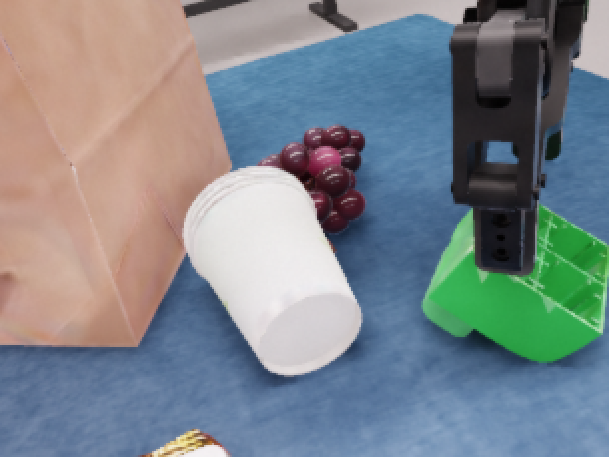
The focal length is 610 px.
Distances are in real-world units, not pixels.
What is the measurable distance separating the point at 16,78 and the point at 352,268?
208 millimetres

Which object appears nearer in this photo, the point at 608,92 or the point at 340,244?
the point at 340,244

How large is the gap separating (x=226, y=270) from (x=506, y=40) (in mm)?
169

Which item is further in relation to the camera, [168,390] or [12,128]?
[168,390]

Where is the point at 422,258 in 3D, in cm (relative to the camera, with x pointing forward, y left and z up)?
(36.5, -6.8, -1.7)

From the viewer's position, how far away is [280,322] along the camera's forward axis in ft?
0.918

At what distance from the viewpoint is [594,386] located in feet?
0.897

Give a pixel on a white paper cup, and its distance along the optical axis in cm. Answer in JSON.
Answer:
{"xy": [238, 228], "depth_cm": 30.2}

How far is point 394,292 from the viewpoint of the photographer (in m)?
0.344

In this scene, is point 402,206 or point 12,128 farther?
point 402,206

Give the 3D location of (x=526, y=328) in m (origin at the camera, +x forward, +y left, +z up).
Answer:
(0.279, -0.097, -0.044)

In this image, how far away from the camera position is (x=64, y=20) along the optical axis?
29.8cm

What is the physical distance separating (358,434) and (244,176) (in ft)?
0.456

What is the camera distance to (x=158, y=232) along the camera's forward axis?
0.368m

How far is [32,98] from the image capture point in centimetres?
26.3

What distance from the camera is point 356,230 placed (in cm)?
40.0

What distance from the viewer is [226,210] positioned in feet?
1.021

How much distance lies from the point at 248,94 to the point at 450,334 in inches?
15.93
